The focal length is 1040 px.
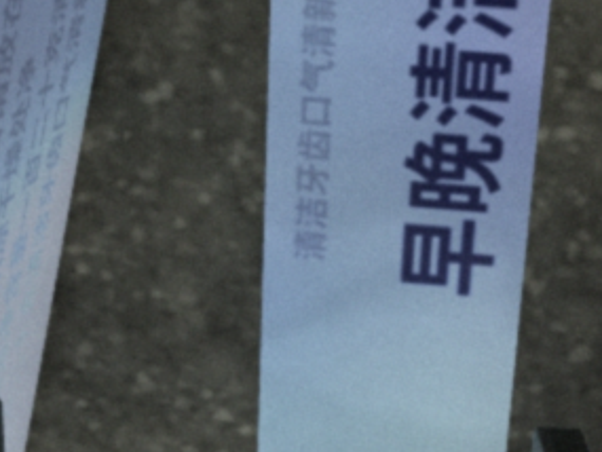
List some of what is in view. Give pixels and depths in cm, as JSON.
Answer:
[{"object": "box", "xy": [415, 406], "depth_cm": 20.3}]

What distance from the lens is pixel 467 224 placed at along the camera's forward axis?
0.625ft

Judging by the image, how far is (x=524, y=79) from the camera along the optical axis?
7.13 inches

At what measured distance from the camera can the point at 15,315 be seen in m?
0.313

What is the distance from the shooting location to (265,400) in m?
0.206

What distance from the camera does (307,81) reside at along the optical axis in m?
0.186

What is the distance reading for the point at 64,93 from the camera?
0.301 meters

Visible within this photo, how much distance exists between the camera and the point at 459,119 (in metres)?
0.185

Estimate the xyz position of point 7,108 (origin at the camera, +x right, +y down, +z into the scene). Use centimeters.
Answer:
(-7.1, -2.9, 25.9)

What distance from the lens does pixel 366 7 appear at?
18.1 cm

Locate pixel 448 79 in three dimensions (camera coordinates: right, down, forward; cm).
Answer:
(2.7, -2.6, 18.3)
